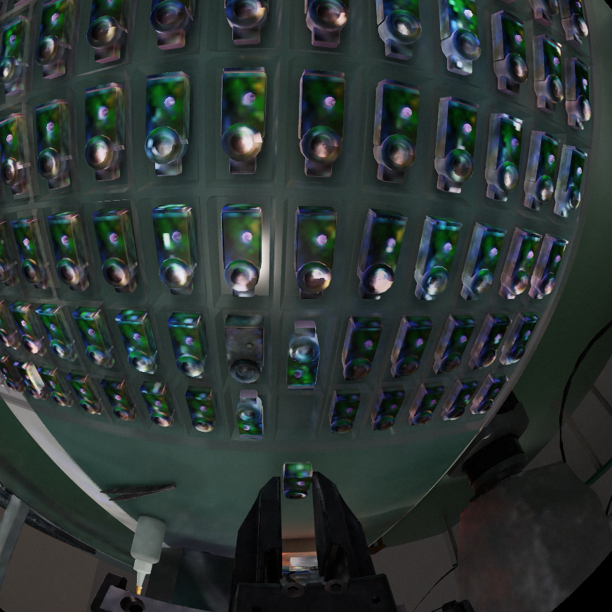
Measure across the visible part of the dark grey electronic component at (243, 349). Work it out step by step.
Real size ~ 1.5 cm
Opposite edges: (225, 349), (263, 349)
Size in pixels = 263 - 225 = 38 px
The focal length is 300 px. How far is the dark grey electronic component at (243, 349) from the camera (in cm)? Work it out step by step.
Depth = focal length * real size / size in pixels = 300 * 1.5 / 38 = 11.8 cm
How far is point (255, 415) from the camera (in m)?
0.133
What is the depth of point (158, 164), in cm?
8.4
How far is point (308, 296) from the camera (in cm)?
10.5
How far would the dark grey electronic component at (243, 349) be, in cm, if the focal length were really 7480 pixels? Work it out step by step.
Depth = focal length * real size / size in pixels = 7480 * 1.5 / 38 = 295.3 cm
